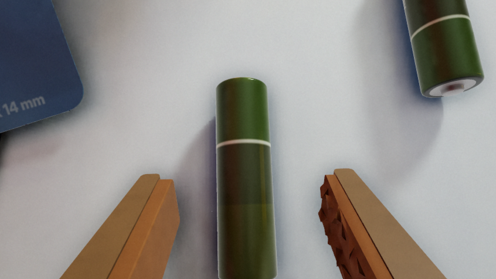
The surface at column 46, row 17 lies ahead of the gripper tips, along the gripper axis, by 1.2 inches.
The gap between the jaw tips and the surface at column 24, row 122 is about 2.6 inches.
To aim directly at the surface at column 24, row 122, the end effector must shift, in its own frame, up.
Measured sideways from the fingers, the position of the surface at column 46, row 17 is 2.1 inches to the left.
